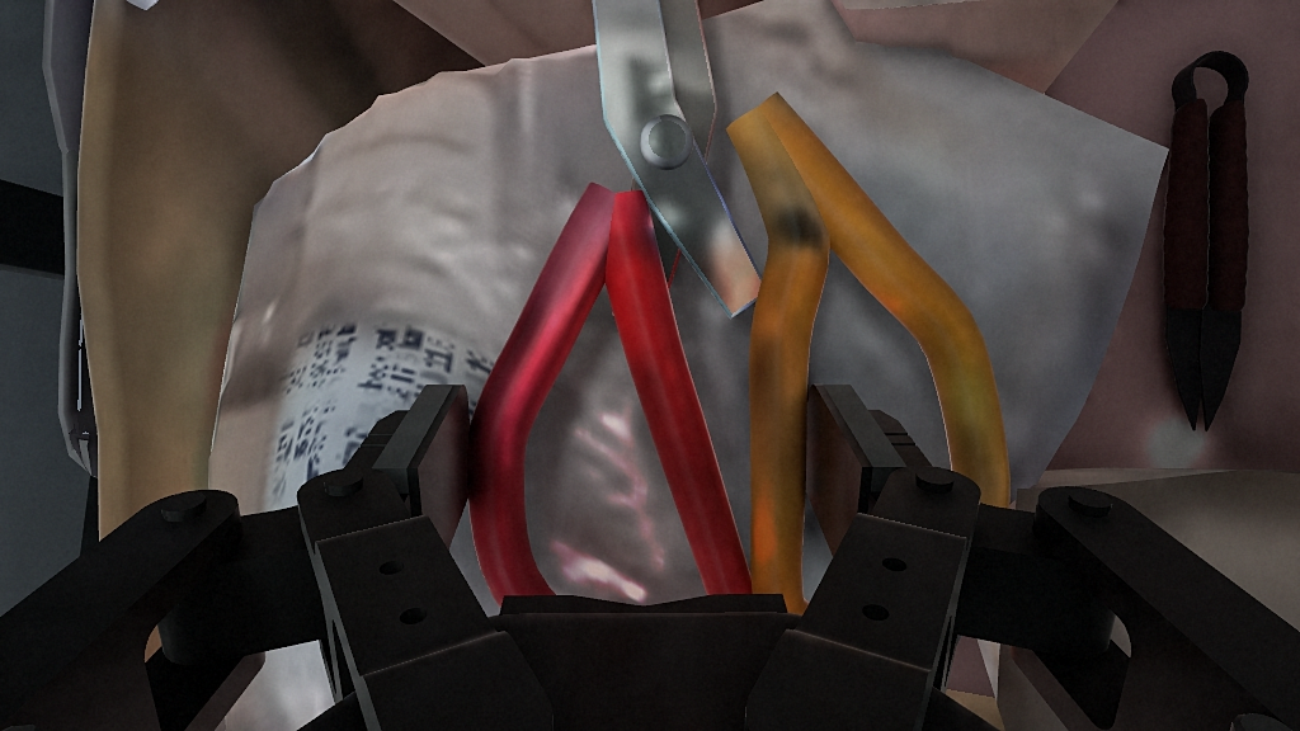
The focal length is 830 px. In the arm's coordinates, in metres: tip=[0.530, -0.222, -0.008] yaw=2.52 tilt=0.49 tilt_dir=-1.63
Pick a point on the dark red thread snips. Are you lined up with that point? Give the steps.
Dark red thread snips: at (1200, 183)
Going straight down, the gripper lands at: (674, 431)
Gap right in the picture ≈ 0.131 m
Gap up in the picture ≈ 0.067 m
Picture right, in the arm's axes = (cos(yaw), sin(yaw)) = (cos(2.52), sin(2.52)) = (-0.813, 0.582)
Picture up, in the arm's axes = (-sin(yaw), cos(yaw)) = (-0.582, -0.813)
Move = gap right × picture right + gap up × picture up = 0.131 × (-0.813, 0.582) + 0.067 × (-0.582, -0.813) = (-0.145, 0.022) m
Goal = tip + move = (0.530, -0.222) + (-0.145, 0.022) = (0.385, -0.200) m
Distance to move = √((-0.145)² + 0.022²) = 0.147 m
Lined up (within 0.02 m)? 0.147 ≥ 0.02, so no
